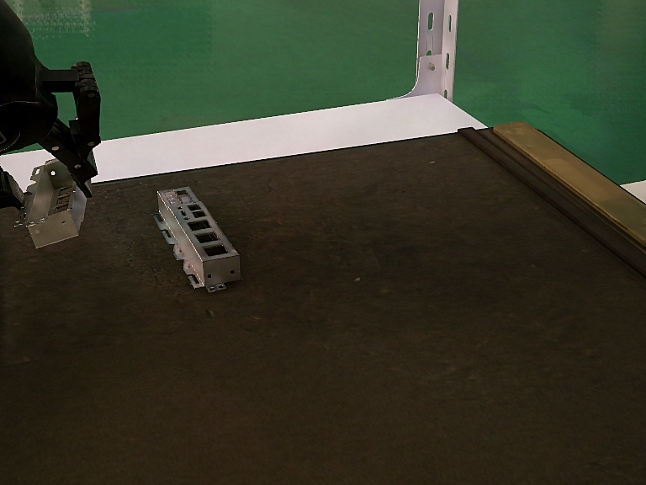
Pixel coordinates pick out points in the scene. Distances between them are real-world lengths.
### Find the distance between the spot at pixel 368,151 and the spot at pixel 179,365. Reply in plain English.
About 348 millimeters apart.

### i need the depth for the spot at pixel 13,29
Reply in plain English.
About 551 millimeters from the camera.

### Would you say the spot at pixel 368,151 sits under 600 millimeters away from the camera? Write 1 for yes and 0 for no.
0

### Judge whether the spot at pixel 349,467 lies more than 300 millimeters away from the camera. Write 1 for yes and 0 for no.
1

